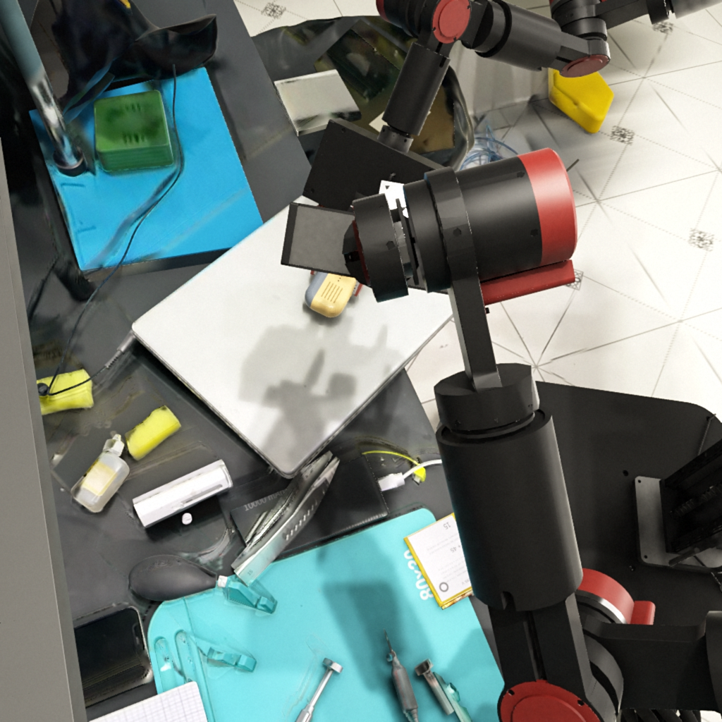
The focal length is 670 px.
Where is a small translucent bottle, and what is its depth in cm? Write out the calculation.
Location: (96, 490)
Edge pixels: (83, 505), (121, 453)
Apparent size = √((121 − 83)² + (505 − 453)²) = 64 px
True size ≈ 6.7 cm
Distance from the camera = focal length × true size ÷ apparent size = 670 × 6.7 ÷ 64 = 70.1 cm
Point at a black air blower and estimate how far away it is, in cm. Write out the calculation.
Location: (163, 582)
Edge pixels: (128, 577), (216, 577)
Apparent size = 216 − 128 = 88 px
True size ≈ 8.4 cm
Distance from the camera = focal length × true size ÷ apparent size = 670 × 8.4 ÷ 88 = 64.0 cm
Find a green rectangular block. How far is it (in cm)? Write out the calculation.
Location: (124, 130)
Edge pixels: (95, 138), (167, 126)
Apparent size = √((167 − 95)² + (138 − 126)²) = 73 px
True size ≈ 9.3 cm
Distance from the camera = focal length × true size ÷ apparent size = 670 × 9.3 ÷ 73 = 85.4 cm
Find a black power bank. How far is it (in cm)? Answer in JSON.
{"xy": [356, 486], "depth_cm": 72.7}
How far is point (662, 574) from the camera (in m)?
1.26
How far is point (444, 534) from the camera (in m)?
0.71
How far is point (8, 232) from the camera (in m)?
0.37
